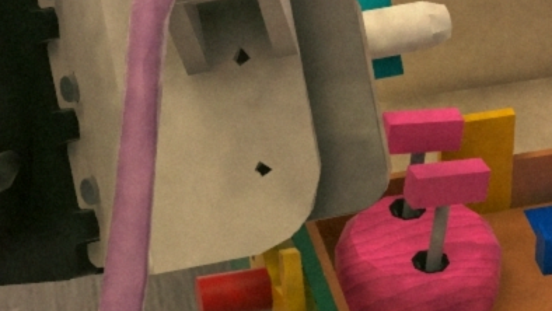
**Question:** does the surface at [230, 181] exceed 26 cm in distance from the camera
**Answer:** Yes.

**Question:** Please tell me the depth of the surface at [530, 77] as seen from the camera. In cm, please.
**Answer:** 87.7 cm.

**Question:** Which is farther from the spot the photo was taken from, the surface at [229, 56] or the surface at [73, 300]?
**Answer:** The surface at [73, 300].

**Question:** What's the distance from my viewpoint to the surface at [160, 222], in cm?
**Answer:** 43.4 cm.

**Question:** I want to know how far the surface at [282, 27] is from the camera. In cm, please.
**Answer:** 42.1 cm.

